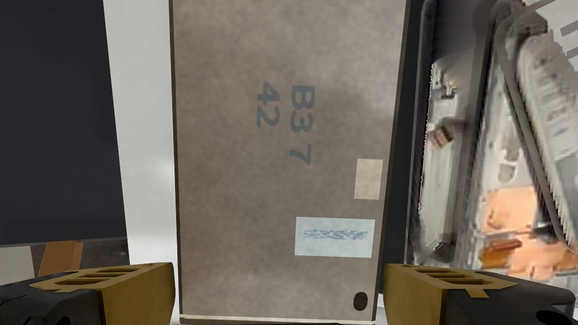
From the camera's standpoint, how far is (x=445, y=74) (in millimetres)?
180

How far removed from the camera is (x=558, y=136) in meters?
0.172

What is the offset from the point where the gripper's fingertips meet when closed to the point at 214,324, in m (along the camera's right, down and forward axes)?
(-0.023, 0.015, 0.001)

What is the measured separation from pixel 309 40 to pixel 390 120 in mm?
35

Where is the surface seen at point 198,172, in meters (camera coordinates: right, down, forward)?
(-0.029, 0.003, 0.140)

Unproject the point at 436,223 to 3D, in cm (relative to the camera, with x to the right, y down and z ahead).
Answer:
(6.9, 2.8, 20.6)

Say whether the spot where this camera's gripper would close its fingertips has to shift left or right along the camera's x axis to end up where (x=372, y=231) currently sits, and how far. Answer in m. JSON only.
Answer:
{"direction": "right", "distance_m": 0.031}

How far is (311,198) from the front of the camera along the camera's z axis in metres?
0.143

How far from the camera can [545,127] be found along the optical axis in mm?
170

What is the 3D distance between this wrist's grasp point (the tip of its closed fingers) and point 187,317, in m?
0.035

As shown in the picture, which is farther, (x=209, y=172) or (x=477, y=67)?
(x=477, y=67)

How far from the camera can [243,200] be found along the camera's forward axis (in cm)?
14.3

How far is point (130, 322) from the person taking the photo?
109 millimetres

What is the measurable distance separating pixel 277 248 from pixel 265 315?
27 millimetres

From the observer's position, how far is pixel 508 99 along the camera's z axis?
0.579ft

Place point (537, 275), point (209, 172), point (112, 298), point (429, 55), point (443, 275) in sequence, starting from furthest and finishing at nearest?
1. point (537, 275)
2. point (429, 55)
3. point (209, 172)
4. point (443, 275)
5. point (112, 298)

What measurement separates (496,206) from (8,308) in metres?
0.184

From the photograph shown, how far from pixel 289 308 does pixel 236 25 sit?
0.316ft

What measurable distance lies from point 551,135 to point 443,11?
2.53 inches

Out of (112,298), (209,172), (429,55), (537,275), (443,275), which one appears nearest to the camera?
(112,298)

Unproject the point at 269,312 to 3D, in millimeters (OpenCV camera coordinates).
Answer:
(-7, 53, 155)

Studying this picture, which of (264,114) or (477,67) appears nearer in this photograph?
(264,114)

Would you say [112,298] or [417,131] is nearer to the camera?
[112,298]

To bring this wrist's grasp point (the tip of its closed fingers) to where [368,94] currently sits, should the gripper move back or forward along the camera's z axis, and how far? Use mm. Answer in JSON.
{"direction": "back", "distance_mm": 21}

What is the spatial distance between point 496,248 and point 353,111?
117 millimetres

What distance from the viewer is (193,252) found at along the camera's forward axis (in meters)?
0.148

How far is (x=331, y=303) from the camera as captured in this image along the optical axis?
0.504 feet
